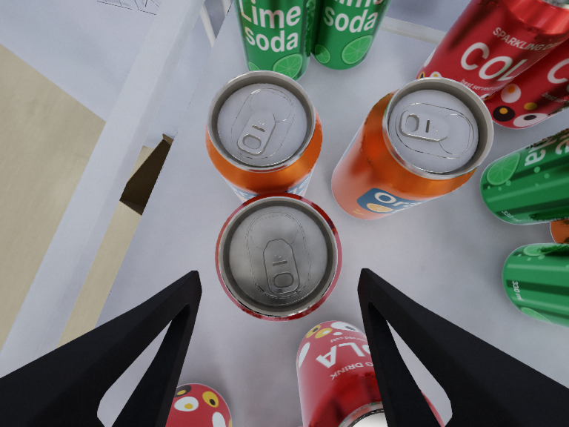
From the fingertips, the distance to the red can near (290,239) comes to 2 cm.
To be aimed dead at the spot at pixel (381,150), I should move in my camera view up.
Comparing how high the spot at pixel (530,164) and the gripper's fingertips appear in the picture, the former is higher.
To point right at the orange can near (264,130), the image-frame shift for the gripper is up.
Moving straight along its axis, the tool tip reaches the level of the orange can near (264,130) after 4 cm.
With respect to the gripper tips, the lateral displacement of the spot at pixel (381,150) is 5 cm right.
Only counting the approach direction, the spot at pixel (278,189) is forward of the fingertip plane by 3 cm.
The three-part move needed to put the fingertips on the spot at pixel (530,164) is 18 cm right, 3 cm up and 9 cm forward.
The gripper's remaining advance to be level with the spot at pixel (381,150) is 4 cm.
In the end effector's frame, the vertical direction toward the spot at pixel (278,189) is up.
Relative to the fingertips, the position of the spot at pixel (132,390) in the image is lower.
